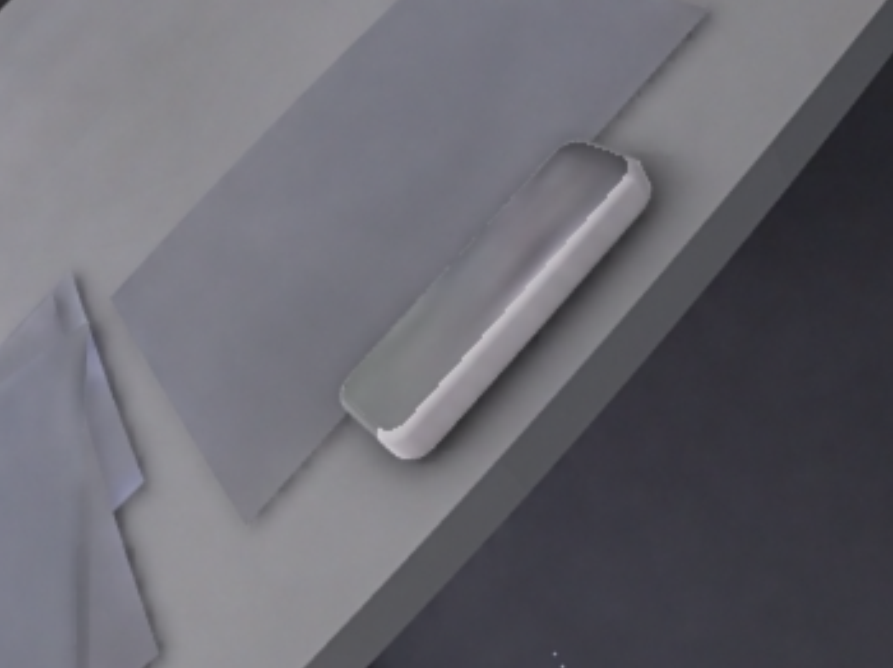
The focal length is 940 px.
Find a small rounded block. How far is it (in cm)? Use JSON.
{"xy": [394, 401], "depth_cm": 31.7}
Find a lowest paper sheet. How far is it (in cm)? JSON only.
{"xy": [121, 452], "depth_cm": 41.2}
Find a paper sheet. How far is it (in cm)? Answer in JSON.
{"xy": [116, 613], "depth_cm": 35.3}
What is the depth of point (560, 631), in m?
1.042
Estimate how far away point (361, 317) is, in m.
0.379
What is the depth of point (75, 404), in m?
0.453
